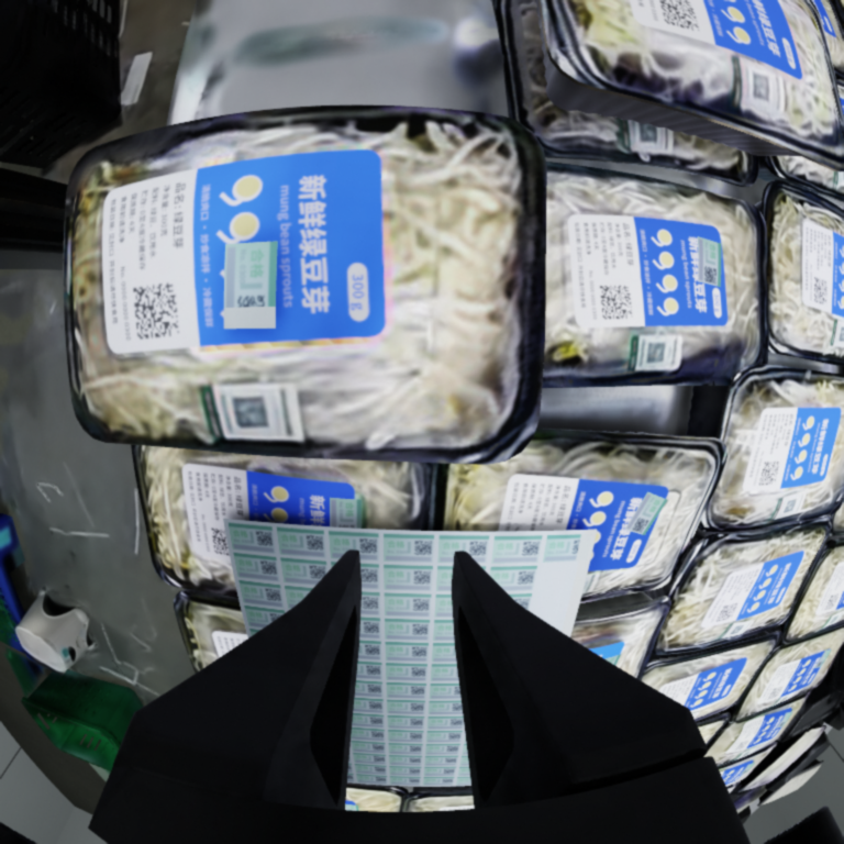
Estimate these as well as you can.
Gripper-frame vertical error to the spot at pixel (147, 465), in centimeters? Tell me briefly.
You'd move 3.1 centimeters down.
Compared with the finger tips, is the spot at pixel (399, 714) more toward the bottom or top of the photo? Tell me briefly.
The spot at pixel (399, 714) is nearer the bottom of the photo than the finger tips.
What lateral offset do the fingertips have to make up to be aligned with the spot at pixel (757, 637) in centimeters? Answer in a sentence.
The left/right gap between the gripper fingers and the spot at pixel (757, 637) measures 32.3 centimeters right.
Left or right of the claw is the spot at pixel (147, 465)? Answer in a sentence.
Relative to my fingers, the spot at pixel (147, 465) is on my left.
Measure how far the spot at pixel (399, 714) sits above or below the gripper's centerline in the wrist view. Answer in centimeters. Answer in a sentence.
For the arm to point straight at the spot at pixel (399, 714), its up/down shift in the gripper's own frame is 21.0 centimeters down.
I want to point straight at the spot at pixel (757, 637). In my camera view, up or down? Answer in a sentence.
The gripper, to aim squarely at the spot at pixel (757, 637), must move in the image down.
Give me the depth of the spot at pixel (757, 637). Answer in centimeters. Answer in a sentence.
The distance between the lens and the spot at pixel (757, 637) is 28.9 centimeters.
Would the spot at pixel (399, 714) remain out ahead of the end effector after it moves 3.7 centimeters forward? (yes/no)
yes
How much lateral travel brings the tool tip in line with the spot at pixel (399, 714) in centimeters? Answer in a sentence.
To be in line with the spot at pixel (399, 714), the fingertips should slide 0.9 centimeters left.
